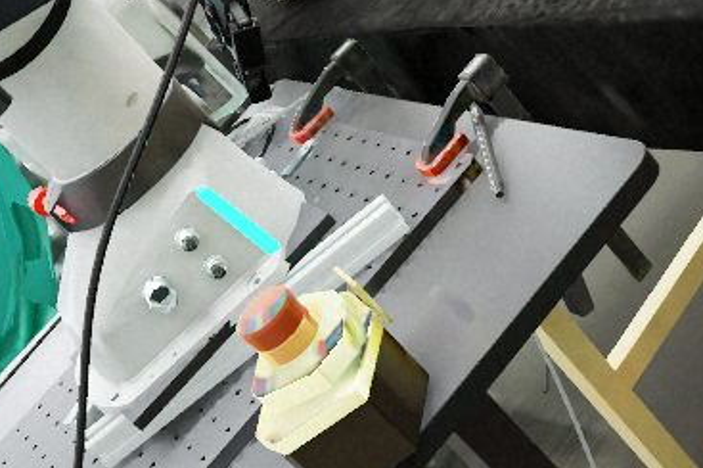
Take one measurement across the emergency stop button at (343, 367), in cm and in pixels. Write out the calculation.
Physical size ~ 9.8 cm
Edges: (258, 425), (392, 335)
Size in pixels = sqrt((392 - 258)**2 + (425 - 335)**2) = 161 px
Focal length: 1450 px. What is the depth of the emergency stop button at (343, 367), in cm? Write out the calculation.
Depth = focal length * physical size / size in pixels = 1450 * 9.8 / 161 = 88.3 cm
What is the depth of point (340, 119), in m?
1.30
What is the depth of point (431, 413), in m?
0.90
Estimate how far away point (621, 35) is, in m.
1.07
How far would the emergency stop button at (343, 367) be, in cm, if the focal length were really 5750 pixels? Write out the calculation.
Depth = focal length * physical size / size in pixels = 5750 * 9.8 / 161 = 350.0 cm
